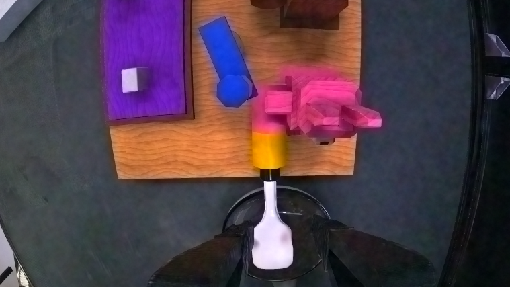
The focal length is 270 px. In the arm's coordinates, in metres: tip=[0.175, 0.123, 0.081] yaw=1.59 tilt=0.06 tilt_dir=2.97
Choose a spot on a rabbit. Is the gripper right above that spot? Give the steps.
Rabbit: at (281, 115)
Going straight down, the gripper lands at: (276, 180)
Gap right in the picture: about 0.003 m
Gap up in the picture: about 0.051 m
Picture right, in the arm's axes = (cos(yaw), sin(yaw)) = (cos(1.59), sin(1.59)) = (-0.019, 1.000)
Picture up, in the arm's axes = (-sin(yaw), cos(yaw)) = (-1.000, -0.019)
Move = gap right * picture right + gap up * picture up = 0.003 * (-0.019, 1.000) + 0.051 * (-1.000, -0.019) = (-0.051, 0.002) m
New position = tip + move = (0.175, 0.123) + (-0.051, 0.002) = (0.124, 0.125) m
Distance to move = sqrt((-0.051)^2 + 0.002^2) = 0.051 m
Lined up (within 0.02 m)? 0.051 >= 0.02, so no
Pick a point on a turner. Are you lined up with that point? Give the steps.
Turner: at (271, 255)
Going straight down, the gripper lands at: (276, 180)
Gap right in the picture: about -0.006 m
Gap up in the picture: about -0.078 m
Picture right, in the arm's axes = (cos(yaw), sin(yaw)) = (cos(1.59), sin(1.59)) = (-0.019, 1.000)
Picture up, in the arm's axes = (-sin(yaw), cos(yaw)) = (-1.000, -0.019)
Move = gap right * picture right + gap up * picture up = -0.006 * (-0.019, 1.000) + (-0.078) * (-1.000, -0.019) = (0.078, -0.005) m
New position = tip + move = (0.175, 0.123) + (0.078, -0.005) = (0.253, 0.118) m
Distance to move = sqrt(0.078^2 + (-0.005)^2) = 0.078 m
Lined up (within 0.02 m)? 0.078 >= 0.02, so no
